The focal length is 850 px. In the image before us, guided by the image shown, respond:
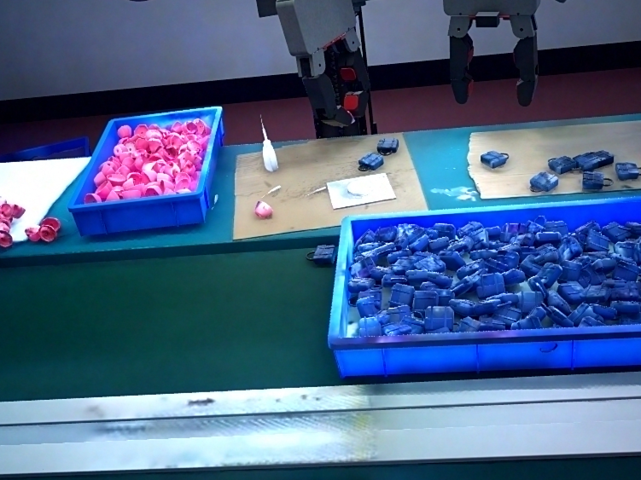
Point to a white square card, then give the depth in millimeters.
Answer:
[335, 187], 1668 millimeters

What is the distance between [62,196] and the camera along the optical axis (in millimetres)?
1807

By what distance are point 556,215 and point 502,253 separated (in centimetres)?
15.6

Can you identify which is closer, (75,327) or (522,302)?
(522,302)

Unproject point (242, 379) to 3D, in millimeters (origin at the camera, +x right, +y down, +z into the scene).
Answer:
(-118, 212, 1278)

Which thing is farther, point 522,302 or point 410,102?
point 410,102

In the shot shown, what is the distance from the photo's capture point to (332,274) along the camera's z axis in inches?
58.21

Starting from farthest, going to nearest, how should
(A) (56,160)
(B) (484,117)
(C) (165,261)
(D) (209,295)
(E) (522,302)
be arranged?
1. (B) (484,117)
2. (A) (56,160)
3. (C) (165,261)
4. (D) (209,295)
5. (E) (522,302)

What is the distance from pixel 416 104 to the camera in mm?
3667

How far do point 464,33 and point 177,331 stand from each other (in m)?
0.795

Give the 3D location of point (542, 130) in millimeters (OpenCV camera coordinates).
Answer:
(461, -227, 1761)

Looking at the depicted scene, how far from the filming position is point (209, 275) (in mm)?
1524

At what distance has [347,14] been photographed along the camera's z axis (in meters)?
1.691

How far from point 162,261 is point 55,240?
0.236 metres

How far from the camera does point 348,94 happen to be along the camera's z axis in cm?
176.5

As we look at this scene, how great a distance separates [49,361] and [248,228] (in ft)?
1.427

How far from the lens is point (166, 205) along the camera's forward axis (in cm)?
159.6

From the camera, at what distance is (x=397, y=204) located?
1.594 meters
